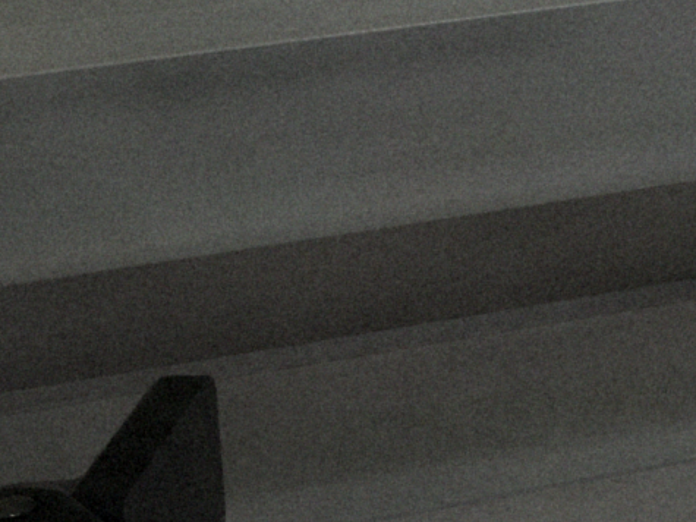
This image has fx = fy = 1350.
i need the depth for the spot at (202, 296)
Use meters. approximately 0.750 m
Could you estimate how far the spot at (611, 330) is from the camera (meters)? approximately 0.783 m
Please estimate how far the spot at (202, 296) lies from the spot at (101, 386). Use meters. approximately 0.079 m
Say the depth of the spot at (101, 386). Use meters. approximately 0.773 m
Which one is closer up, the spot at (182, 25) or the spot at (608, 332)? the spot at (182, 25)
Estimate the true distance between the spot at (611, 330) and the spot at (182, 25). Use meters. approximately 0.525 m
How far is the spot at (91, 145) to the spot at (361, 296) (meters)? approximately 0.463 m
